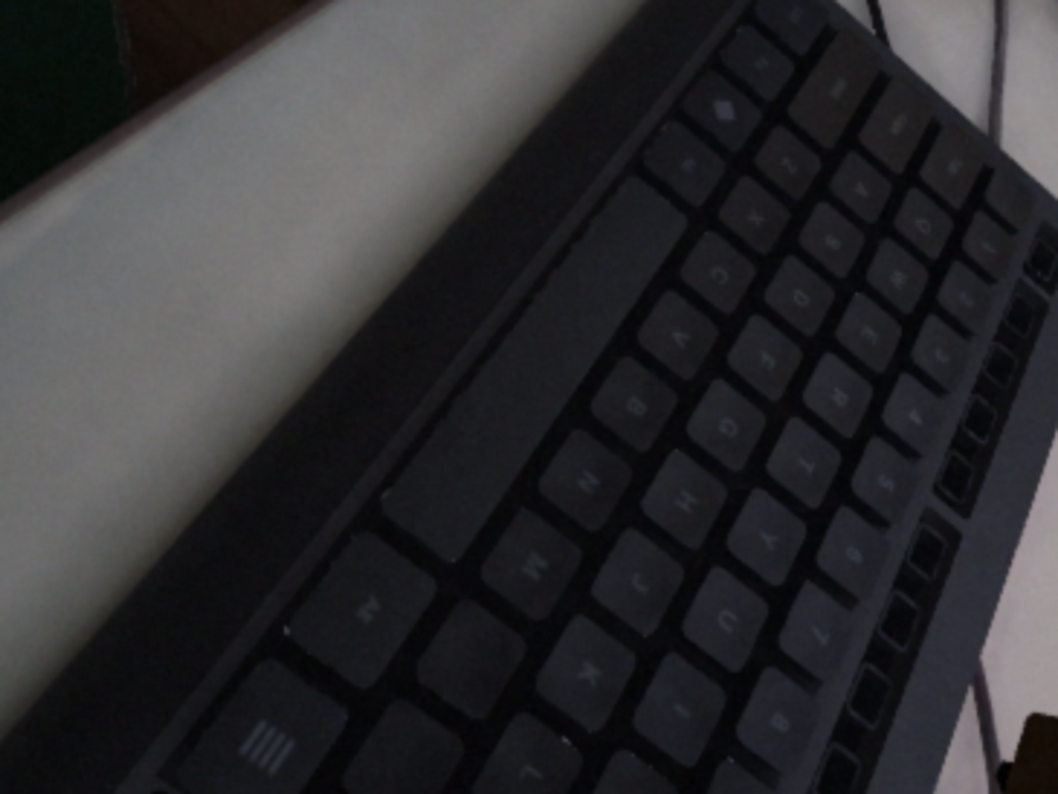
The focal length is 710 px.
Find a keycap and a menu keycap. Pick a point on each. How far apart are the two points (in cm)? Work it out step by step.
Keycap: at (386, 607), depth: about 12.0 cm
Menu keycap: at (271, 760), depth: about 10.9 cm
Offset in the image plane: about 2.6 cm
Depth offset = 12.0 - 10.9 = 1.1 cm
Distance = sqrt(offset in the image plane^2 + depth offset^2) = sqrt(2.6^2 + 1.1^2) = 2.8 cm
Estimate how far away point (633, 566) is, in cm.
13.5
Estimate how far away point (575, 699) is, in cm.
12.6
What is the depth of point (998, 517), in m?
0.170
